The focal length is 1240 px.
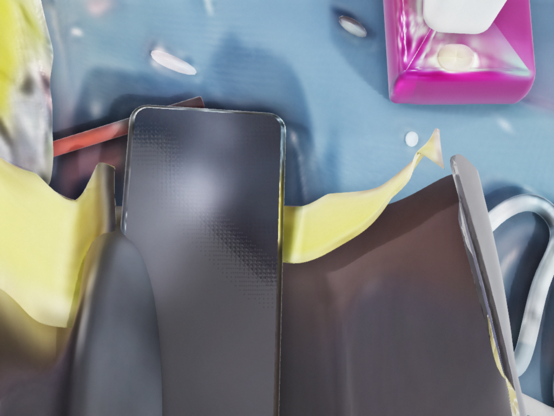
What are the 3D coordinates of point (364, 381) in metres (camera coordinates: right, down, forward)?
(0.035, 0.069, 0.494)

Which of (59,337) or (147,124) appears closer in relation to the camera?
(59,337)

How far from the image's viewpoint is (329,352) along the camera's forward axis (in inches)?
20.32

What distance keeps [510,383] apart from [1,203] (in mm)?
209

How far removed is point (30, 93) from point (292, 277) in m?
0.13

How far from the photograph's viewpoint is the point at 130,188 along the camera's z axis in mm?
517

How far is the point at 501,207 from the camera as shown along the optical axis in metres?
0.53

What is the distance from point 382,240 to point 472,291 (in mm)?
45

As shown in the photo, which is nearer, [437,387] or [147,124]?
[437,387]

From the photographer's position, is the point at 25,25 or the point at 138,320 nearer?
the point at 138,320

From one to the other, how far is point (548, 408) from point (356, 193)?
0.392 feet

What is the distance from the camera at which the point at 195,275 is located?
50.4 cm

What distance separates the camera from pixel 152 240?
0.51 m

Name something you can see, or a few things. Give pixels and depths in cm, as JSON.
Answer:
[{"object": "black smartphone", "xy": [175, 176], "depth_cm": 52.1}]

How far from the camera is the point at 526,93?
536mm

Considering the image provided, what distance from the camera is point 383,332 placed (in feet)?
1.63

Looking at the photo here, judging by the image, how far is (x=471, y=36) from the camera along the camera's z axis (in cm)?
52.5

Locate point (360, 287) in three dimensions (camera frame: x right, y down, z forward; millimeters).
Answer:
(34, 33, 510)
